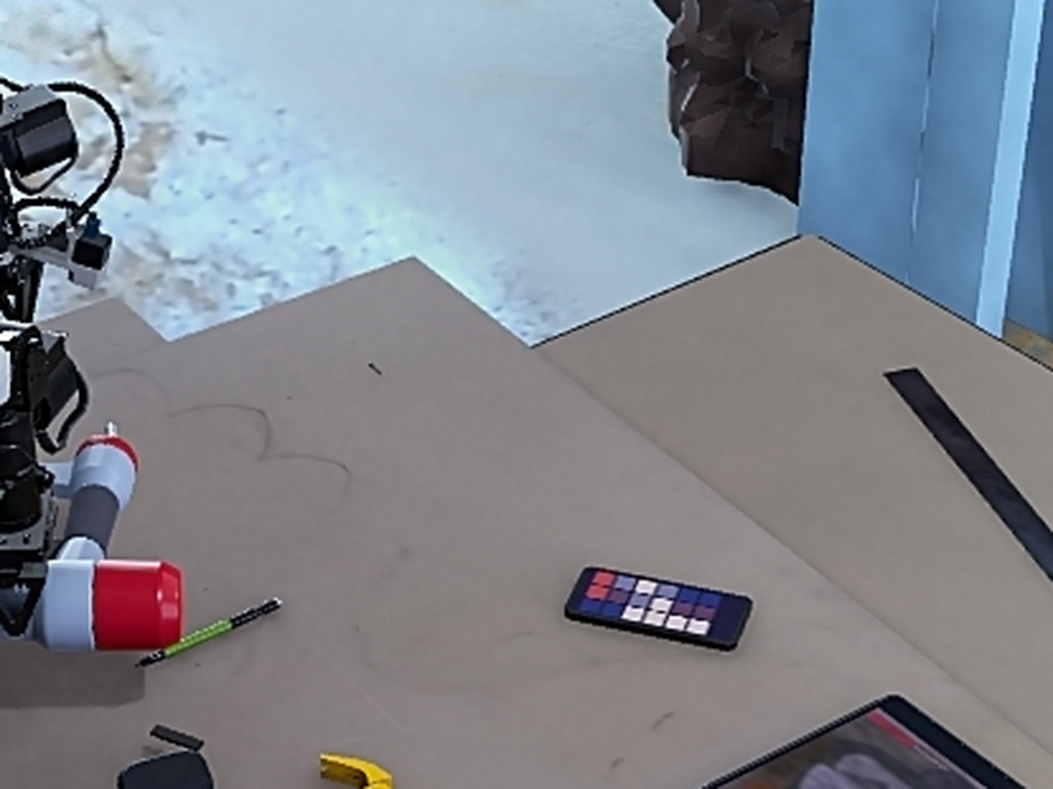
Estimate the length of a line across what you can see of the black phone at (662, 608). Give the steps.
Actual size ≈ 16.0 cm
Edges: (572, 591), (745, 625)
Size in pixels = sqrt((745 - 572)^2 + (625 - 591)^2) = 176 px
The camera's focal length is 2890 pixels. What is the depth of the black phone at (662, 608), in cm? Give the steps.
Depth = focal length * actual size / size in pixels = 2890 * 16.0 / 176 = 262.7 cm
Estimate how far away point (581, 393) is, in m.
2.907
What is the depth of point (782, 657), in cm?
256.0
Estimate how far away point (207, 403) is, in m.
2.913
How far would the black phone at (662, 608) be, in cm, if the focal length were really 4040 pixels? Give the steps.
Depth = focal length * actual size / size in pixels = 4040 * 16.0 / 176 = 367.3 cm
